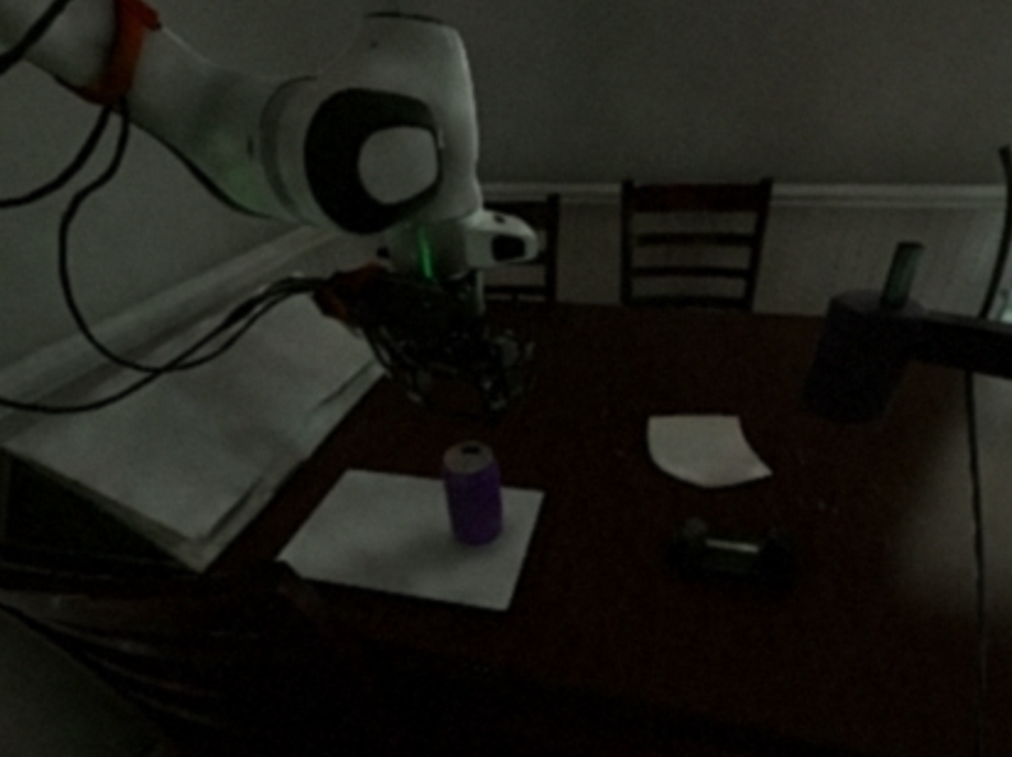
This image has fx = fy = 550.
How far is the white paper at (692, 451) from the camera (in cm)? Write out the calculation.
Real span: about 15.2 cm
Edge pixels: (649, 451), (754, 451)
Span in pixels = 754 - 649 = 105 px
Depth = focal length * real span / span in pixels = 550 * 15.2 / 105 = 79.6 cm
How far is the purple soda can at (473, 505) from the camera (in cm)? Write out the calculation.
Real span: about 12.5 cm
Edge pixels: (467, 441), (477, 545)
Span in pixels = sqrt((477 - 467)^2 + (545 - 441)^2) = 104 px
Depth = focal length * real span / span in pixels = 550 * 12.5 / 104 = 66.1 cm
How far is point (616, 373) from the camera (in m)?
1.037
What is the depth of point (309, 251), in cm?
134.9
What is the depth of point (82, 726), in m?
0.937
